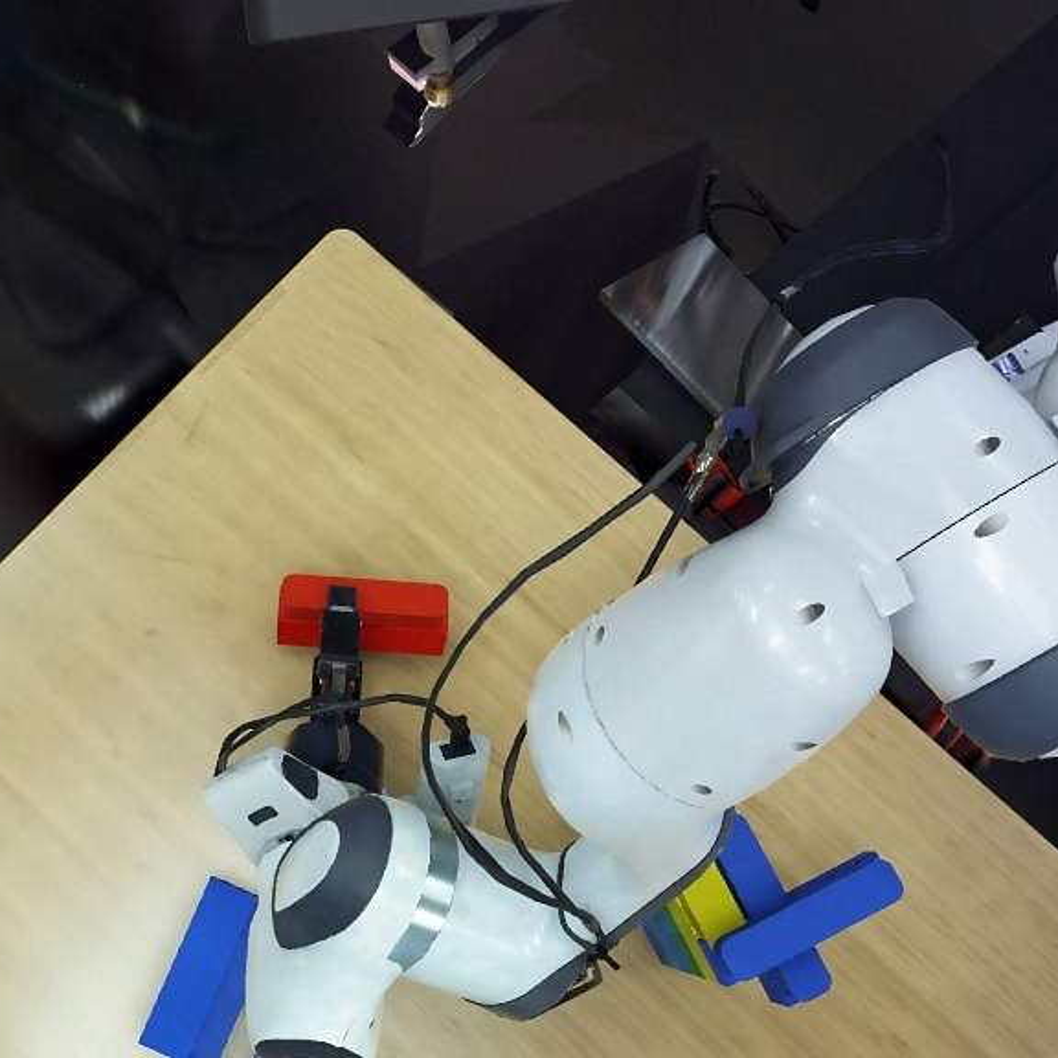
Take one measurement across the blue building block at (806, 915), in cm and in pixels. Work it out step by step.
Real size ≈ 13.0 cm
Opposite edges: (710, 966), (894, 869)
Size in pixels = √((894 − 710)² + (966 − 869)²) = 208 px
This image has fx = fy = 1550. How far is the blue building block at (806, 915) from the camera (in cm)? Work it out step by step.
Distance from the camera = focal length × real size ÷ size in pixels = 1550 × 13.0 ÷ 208 = 96.9 cm
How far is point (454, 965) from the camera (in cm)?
88.9
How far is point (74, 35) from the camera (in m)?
2.148
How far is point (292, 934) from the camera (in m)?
0.902
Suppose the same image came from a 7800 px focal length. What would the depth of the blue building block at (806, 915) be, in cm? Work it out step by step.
Distance from the camera = focal length × real size ÷ size in pixels = 7800 × 13.0 ÷ 208 = 487.5 cm
